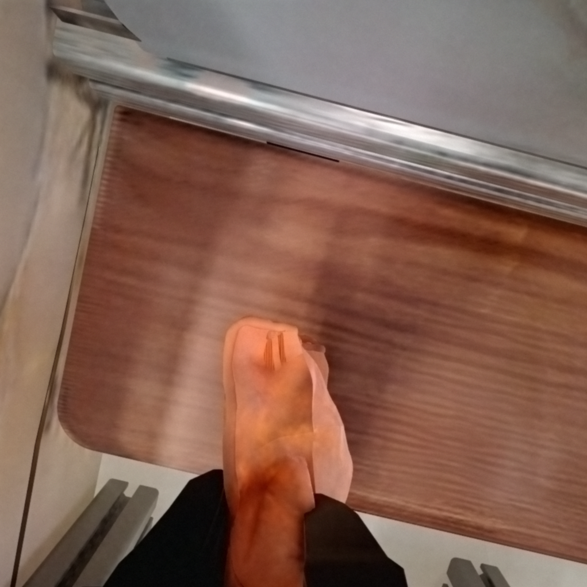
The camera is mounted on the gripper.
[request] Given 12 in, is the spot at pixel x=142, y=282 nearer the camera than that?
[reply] yes
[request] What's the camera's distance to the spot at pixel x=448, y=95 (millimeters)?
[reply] Looks like 105 mm.
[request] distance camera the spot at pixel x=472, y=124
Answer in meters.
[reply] 0.119 m.
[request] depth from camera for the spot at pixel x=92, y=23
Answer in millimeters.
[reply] 115 mm or so.
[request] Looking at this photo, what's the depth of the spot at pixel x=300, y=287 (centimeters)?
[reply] It's roughly 17.5 cm from the lens.
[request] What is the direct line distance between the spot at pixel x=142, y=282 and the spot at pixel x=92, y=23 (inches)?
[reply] Around 4.0 in, point to point.
